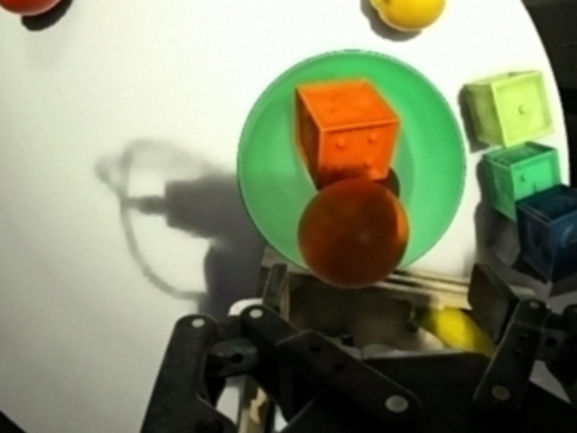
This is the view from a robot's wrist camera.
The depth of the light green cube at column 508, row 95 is 23 cm.
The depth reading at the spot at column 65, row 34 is 27 cm.
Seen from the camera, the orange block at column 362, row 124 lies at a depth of 21 cm.
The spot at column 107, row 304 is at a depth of 37 cm.
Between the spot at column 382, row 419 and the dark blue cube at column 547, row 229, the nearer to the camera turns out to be the spot at column 382, row 419.
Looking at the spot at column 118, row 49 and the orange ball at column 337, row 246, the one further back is the spot at column 118, row 49.
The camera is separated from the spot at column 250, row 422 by 40 cm.
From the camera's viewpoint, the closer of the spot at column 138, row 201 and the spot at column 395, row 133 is the spot at column 395, row 133.
